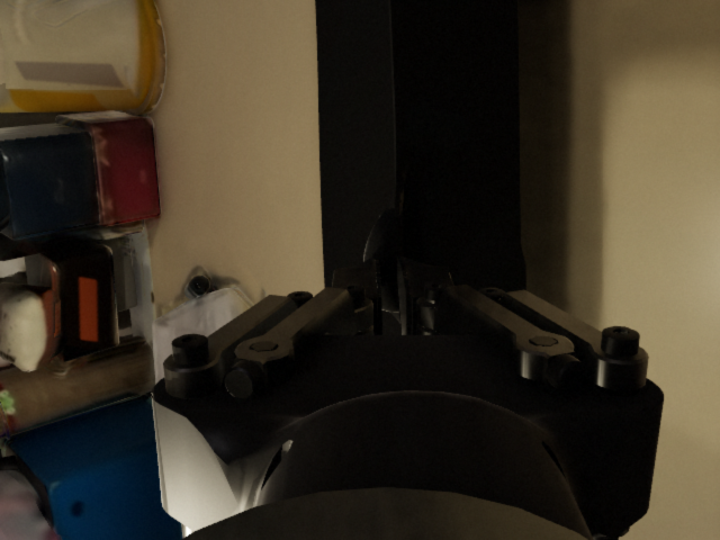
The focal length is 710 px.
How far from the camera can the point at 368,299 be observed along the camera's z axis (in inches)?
6.95

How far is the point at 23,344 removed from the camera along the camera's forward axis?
59.9 cm

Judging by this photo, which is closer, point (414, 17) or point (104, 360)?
point (414, 17)

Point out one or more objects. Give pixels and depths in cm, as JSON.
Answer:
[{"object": "blue container", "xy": [65, 185], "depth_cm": 57.7}]

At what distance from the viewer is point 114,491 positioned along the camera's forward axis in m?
0.63

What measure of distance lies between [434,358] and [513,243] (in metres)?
0.15

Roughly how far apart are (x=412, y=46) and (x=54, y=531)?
53.7 centimetres

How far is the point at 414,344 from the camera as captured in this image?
149 millimetres

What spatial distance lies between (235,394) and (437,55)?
0.497ft

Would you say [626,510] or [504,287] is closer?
[626,510]

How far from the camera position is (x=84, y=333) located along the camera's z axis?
63.4cm

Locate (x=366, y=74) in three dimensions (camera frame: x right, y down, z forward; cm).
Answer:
(0.4, -11.1, 40.5)

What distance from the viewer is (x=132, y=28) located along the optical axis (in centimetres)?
55.2

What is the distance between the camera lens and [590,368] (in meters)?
0.13

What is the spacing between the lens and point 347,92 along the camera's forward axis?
1.379 feet

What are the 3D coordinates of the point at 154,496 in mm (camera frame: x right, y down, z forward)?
(-192, 211, 667)

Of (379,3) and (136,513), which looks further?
(136,513)

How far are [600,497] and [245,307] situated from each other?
45.1 centimetres
